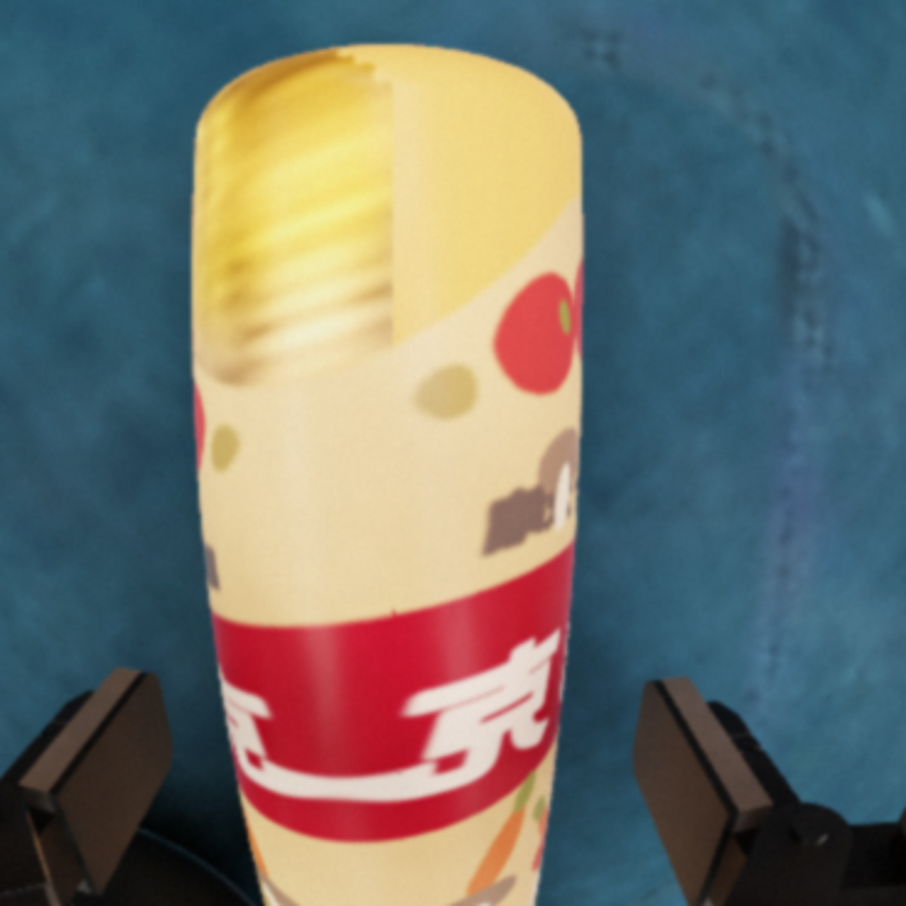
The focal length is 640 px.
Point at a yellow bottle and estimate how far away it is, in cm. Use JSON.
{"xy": [457, 367], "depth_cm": 7.1}
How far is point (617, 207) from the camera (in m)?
0.12
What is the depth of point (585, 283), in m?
0.13
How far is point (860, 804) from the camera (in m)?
0.14
